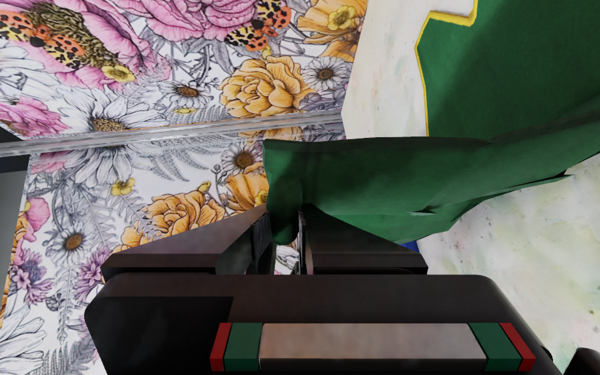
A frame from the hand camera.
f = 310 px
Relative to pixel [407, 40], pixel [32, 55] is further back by 19.0 cm.
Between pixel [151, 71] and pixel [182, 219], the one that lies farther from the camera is pixel [182, 219].
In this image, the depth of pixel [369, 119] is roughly 66.8 cm.
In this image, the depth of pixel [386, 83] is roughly 55.2 cm.
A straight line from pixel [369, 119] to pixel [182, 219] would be 57.2 cm long.
